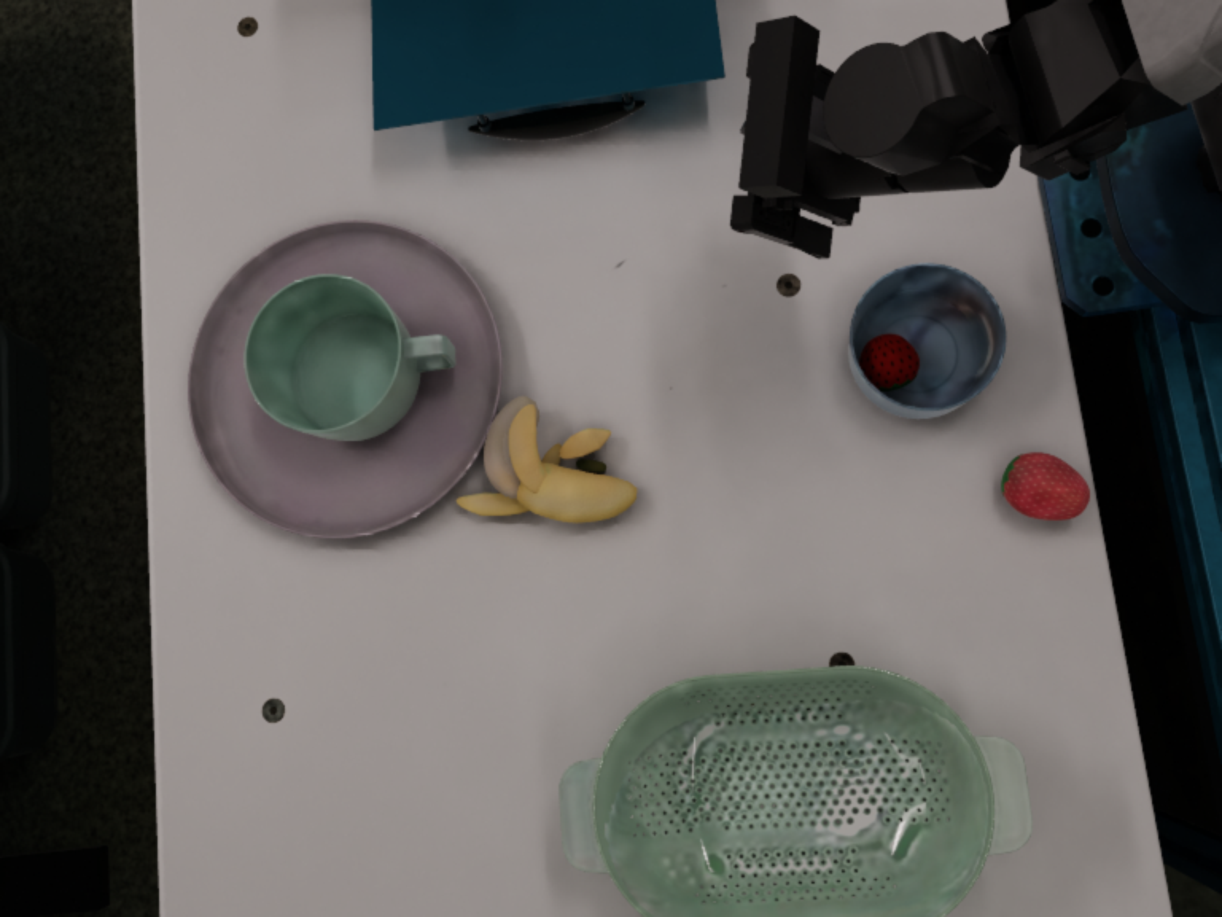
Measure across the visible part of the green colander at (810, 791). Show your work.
Physical span ~ 31.2 cm
Edges: (558, 791), (1029, 791)
Span in pixels = 1029 - 558 = 471 px
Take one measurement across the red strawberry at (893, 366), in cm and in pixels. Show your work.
Physical span ~ 4.4 cm
Edges: (868, 341), (909, 382)
Span in pixels = sqrt((909 - 868)**2 + (382 - 341)**2) = 58 px
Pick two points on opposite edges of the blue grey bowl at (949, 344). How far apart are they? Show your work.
Physical span ~ 11.7 cm
Edges: (857, 383), (991, 294)
Span in pixels = sqrt((991 - 857)**2 + (383 - 294)**2) = 161 px
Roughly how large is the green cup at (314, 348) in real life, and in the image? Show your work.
Physical span ~ 13.6 cm
Edges: (259, 312), (408, 409)
Span in pixels = sqrt((408 - 259)**2 + (409 - 312)**2) = 178 px
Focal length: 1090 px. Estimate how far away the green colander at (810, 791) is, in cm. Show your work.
Depth = focal length * physical span / span in pixels = 1090 * 31.2 / 471 = 72.2 cm
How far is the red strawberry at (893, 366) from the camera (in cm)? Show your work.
Depth = focal length * physical span / span in pixels = 1090 * 4.4 / 58 = 82.7 cm
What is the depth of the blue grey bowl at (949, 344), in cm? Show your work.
Depth = focal length * physical span / span in pixels = 1090 * 11.7 / 161 = 79.2 cm
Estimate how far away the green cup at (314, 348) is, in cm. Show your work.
Depth = focal length * physical span / span in pixels = 1090 * 13.6 / 178 = 83.3 cm
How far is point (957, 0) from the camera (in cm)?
90.7
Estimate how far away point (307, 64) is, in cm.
97.2
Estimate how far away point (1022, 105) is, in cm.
59.2
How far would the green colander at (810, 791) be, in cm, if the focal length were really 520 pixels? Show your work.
Depth = focal length * physical span / span in pixels = 520 * 31.2 / 471 = 34.4 cm
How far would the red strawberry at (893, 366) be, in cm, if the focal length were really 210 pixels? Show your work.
Depth = focal length * physical span / span in pixels = 210 * 4.4 / 58 = 15.9 cm
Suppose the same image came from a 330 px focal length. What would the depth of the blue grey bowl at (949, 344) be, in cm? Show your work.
Depth = focal length * physical span / span in pixels = 330 * 11.7 / 161 = 24.0 cm
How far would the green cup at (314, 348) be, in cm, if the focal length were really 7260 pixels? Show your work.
Depth = focal length * physical span / span in pixels = 7260 * 13.6 / 178 = 554.7 cm
